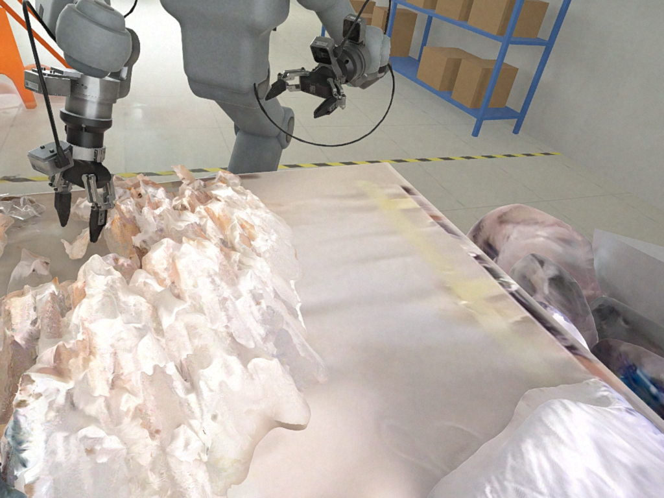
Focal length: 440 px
Which is nearer to us in this shot, the spot at pixel (215, 492) or the spot at pixel (377, 60)? The spot at pixel (215, 492).
Measure the straight-line distance from the spot at pixel (317, 68) to the spot at pixel (244, 52). 350 millimeters.
Ranking the spot at pixel (616, 450) and the spot at pixel (317, 68) by distance from the camera, which comes out farther? The spot at pixel (317, 68).
Quick one: depth of the spot at pixel (167, 279)? 607 millimeters.
